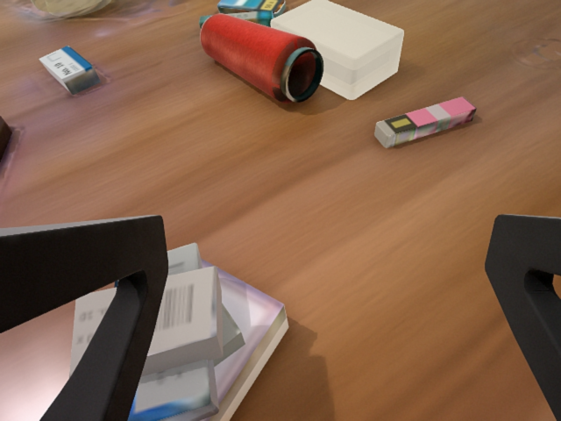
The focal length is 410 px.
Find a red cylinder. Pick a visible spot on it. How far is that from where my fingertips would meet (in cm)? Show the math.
Where the fingertips would meet: pixel (327, 241), depth ≈ 9.4 cm
Red cylinder: pixel (286, 53), depth ≈ 29.8 cm
Forward = object depth − fingertip depth = 29.8 − 9.4 = 20.4 cm
Right of the fingertips ≈ -0.7 cm
Down from the fingertips ≈ -12.2 cm
Straight-line distance = √(forward² + right² + down²) = √(20.4² + (-0.7)² + (-12.2)²) = 23.8 cm
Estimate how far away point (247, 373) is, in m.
0.180
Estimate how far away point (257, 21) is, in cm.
41.1
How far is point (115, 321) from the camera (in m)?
0.075
